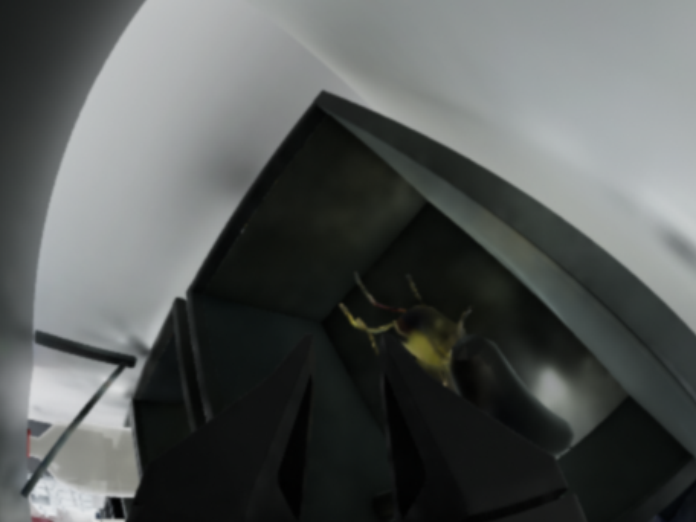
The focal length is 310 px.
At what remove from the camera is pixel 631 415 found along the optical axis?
91mm

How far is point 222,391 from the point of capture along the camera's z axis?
5.43 inches

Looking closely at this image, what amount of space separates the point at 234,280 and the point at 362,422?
12.6cm

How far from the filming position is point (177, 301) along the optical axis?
19.2 centimetres

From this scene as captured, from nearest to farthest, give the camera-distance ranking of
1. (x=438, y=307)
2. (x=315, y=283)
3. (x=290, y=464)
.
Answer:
(x=290, y=464) < (x=438, y=307) < (x=315, y=283)

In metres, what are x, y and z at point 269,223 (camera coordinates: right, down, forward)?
(-0.046, -0.022, 0.176)

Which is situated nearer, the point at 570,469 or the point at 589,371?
the point at 570,469

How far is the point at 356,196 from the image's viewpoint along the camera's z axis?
19.3 centimetres

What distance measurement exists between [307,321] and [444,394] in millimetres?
195

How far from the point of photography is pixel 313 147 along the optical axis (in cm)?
15.8

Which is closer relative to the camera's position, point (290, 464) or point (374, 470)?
point (290, 464)

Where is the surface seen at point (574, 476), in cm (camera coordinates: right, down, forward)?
(10.7, 10.5, 9.4)

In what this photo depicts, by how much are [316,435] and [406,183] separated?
169mm

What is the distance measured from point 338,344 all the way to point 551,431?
18.0 cm

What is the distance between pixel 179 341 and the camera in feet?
0.553

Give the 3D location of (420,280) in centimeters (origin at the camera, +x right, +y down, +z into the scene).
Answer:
(5.0, 1.3, 21.1)

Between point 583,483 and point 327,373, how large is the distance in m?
0.175

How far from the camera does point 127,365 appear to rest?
0.227 m

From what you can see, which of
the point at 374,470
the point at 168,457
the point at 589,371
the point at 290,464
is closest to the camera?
the point at 168,457

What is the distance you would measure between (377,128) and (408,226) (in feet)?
0.442

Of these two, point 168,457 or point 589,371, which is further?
point 589,371

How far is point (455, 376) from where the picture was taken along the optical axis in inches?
2.91

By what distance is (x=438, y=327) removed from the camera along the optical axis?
5.87 inches
